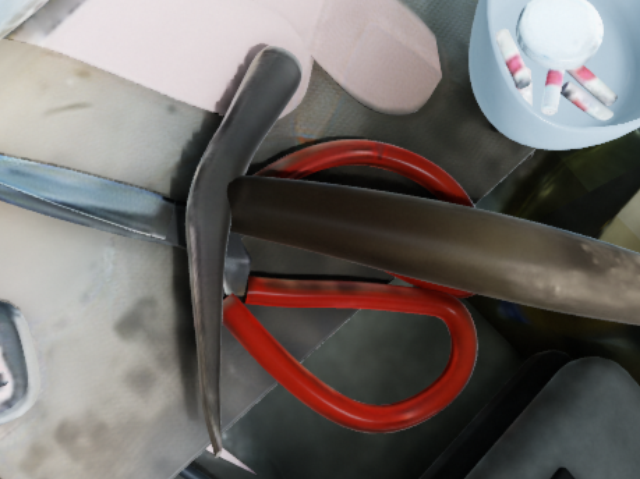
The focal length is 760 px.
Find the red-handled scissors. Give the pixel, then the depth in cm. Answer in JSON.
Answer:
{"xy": [293, 376], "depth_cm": 26.9}

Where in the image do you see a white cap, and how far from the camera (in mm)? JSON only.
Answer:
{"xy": [540, 31], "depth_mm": 339}

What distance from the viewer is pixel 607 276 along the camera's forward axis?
27.6cm

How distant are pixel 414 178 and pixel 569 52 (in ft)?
0.319

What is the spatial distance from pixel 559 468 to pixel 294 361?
48.7 cm

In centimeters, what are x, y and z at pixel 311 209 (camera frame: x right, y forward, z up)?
(-0.3, 26.3, 1.0)

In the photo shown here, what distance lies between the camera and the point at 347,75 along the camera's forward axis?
1.043ft

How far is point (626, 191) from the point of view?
74.2 centimetres

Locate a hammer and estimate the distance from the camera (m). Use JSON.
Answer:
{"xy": [431, 254], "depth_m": 0.267}

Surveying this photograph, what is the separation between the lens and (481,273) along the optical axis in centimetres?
27.0

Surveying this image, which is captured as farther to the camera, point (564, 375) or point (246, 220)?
point (564, 375)

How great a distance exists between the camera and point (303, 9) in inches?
12.61

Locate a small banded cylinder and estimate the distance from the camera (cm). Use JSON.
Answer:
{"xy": [558, 75], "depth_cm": 33.9}

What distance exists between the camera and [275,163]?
0.290 metres

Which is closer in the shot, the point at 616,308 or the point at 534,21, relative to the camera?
the point at 616,308

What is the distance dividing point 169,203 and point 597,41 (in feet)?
0.670

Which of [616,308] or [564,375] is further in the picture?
[564,375]

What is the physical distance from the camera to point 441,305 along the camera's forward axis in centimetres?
29.3

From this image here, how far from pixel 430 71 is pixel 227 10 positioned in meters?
0.090

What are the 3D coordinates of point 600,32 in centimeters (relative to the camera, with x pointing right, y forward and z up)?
(12.7, 33.8, 9.4)

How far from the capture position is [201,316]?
24.4 cm
